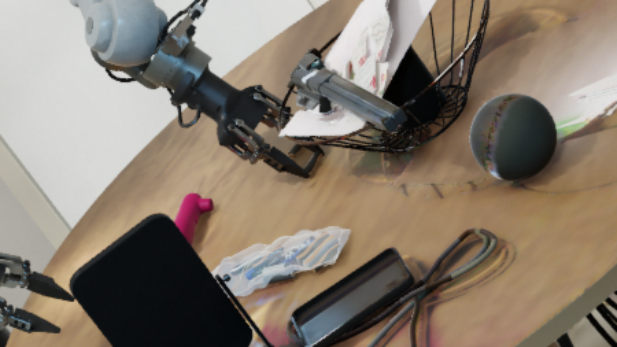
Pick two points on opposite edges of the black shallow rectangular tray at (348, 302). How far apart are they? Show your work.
Real span ≈ 14.8 cm
Edges: (298, 336), (405, 264)
Span in the image = √((405 - 298)² + (336 - 264)²) = 129 px
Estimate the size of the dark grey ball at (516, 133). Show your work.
Real span ≈ 10.1 cm
Edges: (482, 167), (544, 106)
Span in the image = √((544 - 482)² + (167 - 106)²) = 87 px
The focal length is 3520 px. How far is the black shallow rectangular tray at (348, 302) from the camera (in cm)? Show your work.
Depth = focal length · real span / span in the image = 3520 · 14.8 / 129 = 403.8 cm
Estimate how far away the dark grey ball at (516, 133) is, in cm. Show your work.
Depth = focal length · real span / span in the image = 3520 · 10.1 / 87 = 408.6 cm
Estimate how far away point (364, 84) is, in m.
4.275
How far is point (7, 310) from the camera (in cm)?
419.7
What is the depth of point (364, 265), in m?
4.102
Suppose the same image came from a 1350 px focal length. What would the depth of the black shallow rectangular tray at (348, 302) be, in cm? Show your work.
Depth = focal length · real span / span in the image = 1350 · 14.8 / 129 = 154.9 cm
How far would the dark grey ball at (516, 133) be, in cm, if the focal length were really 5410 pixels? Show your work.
Depth = focal length · real span / span in the image = 5410 · 10.1 / 87 = 628.1 cm
